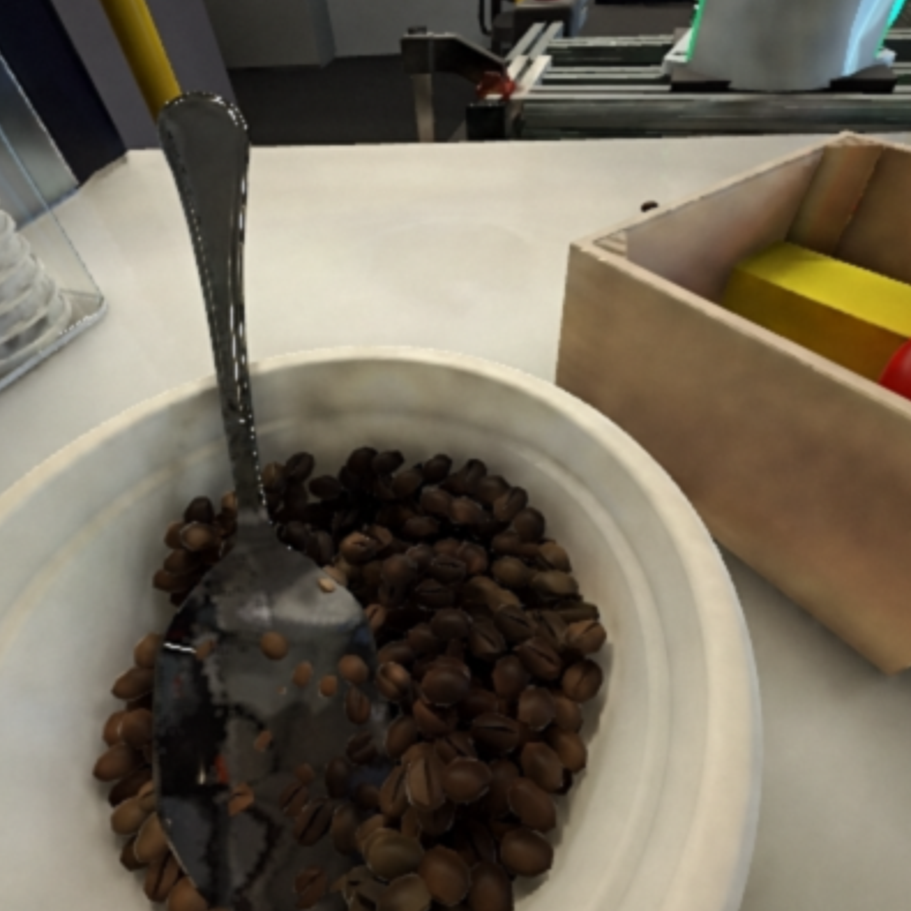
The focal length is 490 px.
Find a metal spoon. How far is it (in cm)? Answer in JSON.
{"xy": [273, 596], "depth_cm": 12.0}
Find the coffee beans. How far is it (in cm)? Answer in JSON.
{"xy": [439, 773], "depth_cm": 9.0}
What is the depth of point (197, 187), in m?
0.14
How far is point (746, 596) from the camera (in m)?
0.14
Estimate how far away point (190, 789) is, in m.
0.10
